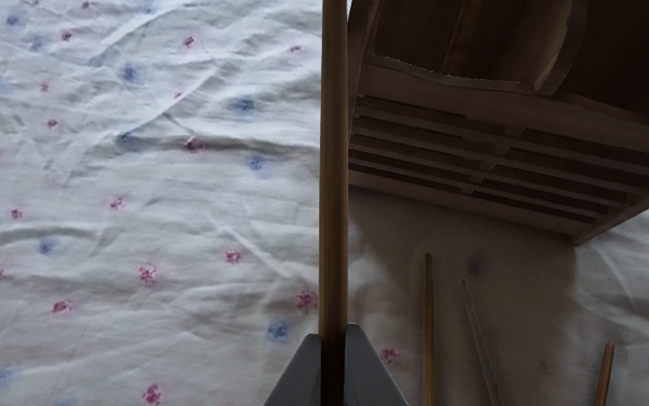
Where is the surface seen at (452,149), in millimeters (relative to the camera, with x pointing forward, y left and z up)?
(221, -56, 24)

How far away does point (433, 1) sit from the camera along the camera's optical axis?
0.747 feet

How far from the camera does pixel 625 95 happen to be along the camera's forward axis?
25.5 cm

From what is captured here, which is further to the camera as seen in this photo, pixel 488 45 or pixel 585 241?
pixel 585 241

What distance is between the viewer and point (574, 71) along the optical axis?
0.250 meters

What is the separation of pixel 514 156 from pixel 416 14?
8.2 cm

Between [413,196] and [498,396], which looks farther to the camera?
[413,196]

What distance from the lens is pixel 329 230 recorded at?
9.6cm

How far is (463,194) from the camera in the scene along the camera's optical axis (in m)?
0.262

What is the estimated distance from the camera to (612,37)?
22.5 cm

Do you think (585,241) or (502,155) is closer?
(502,155)

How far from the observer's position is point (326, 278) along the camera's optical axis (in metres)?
0.099

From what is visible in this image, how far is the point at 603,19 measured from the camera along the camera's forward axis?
217 millimetres

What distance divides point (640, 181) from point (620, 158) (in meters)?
0.025

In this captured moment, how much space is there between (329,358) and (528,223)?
0.674 feet

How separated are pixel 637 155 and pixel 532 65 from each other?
0.192 ft

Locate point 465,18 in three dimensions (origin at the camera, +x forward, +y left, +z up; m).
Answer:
(0.200, -0.057, 0.074)
